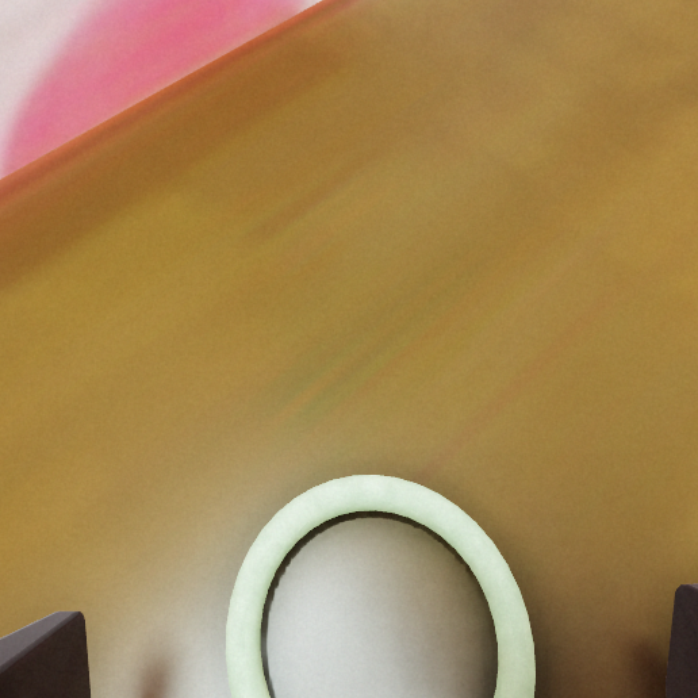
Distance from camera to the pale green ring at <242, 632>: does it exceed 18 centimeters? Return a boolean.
False
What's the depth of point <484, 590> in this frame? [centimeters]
9.9 centimeters.
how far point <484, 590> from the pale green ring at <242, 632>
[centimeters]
3.3 centimeters.
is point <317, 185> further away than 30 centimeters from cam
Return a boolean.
False
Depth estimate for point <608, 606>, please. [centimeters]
10.2 centimeters.
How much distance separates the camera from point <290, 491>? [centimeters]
11.1 centimeters.
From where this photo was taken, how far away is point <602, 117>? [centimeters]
14.8 centimeters.
